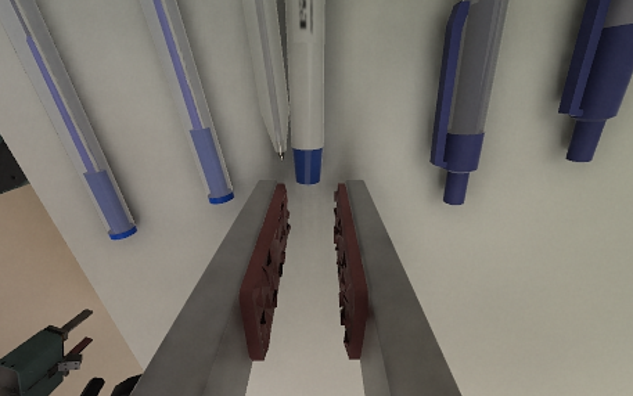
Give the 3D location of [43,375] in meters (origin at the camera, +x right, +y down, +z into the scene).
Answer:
(-0.520, 0.339, 0.501)

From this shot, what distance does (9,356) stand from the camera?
462 millimetres

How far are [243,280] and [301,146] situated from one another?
4.0cm

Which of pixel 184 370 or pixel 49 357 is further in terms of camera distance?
pixel 49 357

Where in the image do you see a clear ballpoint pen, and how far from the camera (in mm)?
(61, 101), 67 mm

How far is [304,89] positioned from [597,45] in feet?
0.230

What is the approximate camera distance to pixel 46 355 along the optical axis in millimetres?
496

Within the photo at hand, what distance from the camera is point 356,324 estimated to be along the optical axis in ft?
0.127

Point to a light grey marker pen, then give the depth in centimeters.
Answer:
(312, 65), 6.0 centimeters

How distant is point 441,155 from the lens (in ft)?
0.232

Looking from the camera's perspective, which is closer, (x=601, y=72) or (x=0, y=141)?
(x=601, y=72)

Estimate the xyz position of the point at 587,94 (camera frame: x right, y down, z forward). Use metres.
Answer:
(0.068, -0.026, 0.064)

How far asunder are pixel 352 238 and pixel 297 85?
39 mm

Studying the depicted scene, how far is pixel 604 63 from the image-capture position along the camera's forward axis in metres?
0.060

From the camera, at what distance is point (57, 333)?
1.735 ft

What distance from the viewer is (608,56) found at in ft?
0.194

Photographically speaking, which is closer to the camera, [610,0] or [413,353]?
[413,353]

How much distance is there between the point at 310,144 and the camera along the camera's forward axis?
6.8cm
